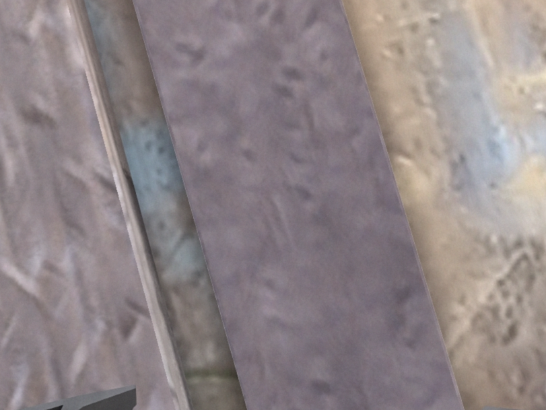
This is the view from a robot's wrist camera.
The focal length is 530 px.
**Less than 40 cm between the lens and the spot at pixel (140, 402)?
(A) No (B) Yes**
B

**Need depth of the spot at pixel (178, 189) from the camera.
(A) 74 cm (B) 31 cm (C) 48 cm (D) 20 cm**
D

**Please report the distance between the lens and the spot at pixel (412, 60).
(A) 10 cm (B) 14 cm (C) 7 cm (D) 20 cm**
D

